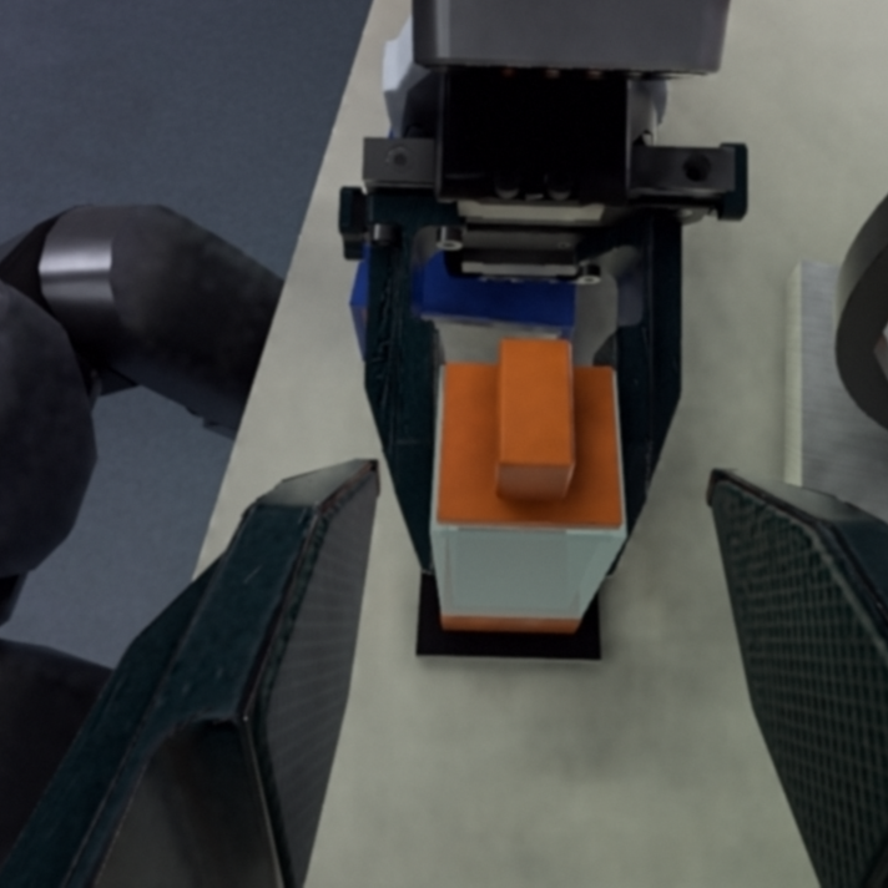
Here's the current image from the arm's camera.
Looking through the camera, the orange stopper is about 11.6 cm away.
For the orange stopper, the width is 3.1 cm.
